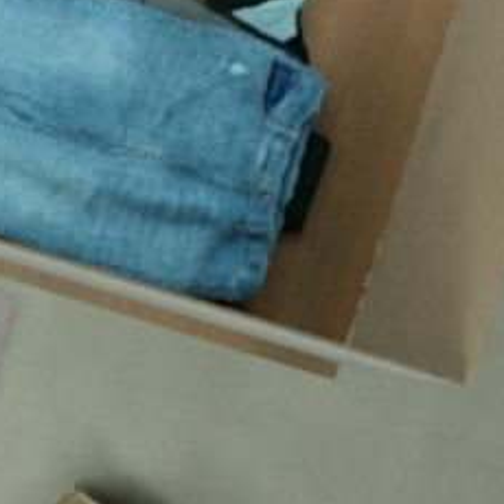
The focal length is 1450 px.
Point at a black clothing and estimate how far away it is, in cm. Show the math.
Location: (299, 215)
Endpoints: (290, 231), (321, 133)
Apparent size = √((321 - 290)² + (231 - 133)²) = 103 px
Physical size ≈ 16.3 cm
Distance from the camera = focal length · physical size / apparent size = 1450 · 16.3 / 103 = 229.5 cm
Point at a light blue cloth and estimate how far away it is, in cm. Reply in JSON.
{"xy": [272, 18], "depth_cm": 227.8}
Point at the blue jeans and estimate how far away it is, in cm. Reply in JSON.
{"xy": [211, 128], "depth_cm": 226.1}
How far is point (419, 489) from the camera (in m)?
3.095
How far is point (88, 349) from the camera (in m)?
3.067
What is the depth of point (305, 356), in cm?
233.8
